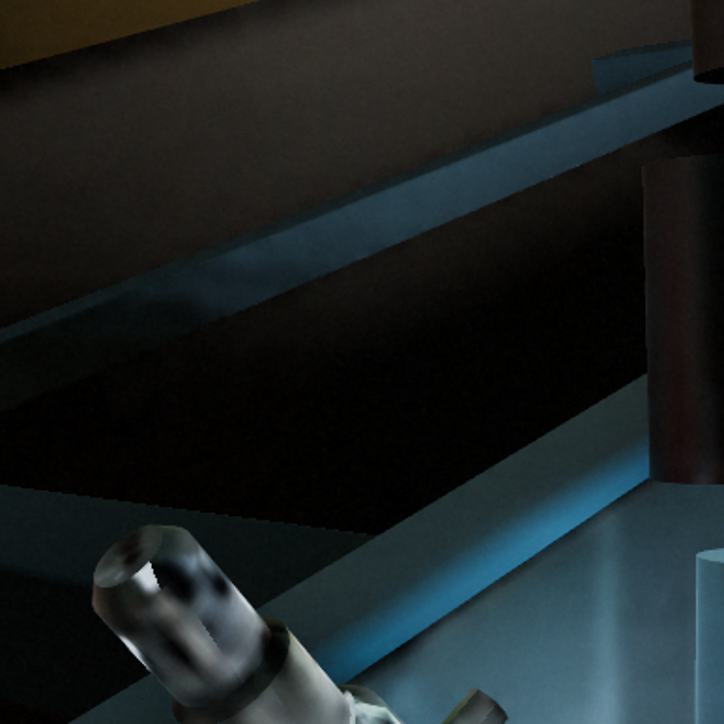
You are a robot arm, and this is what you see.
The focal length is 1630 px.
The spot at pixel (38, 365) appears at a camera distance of 48.3 cm.
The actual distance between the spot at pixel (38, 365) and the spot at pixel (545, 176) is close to 24.1 cm.
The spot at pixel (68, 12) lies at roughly 51.8 cm from the camera.
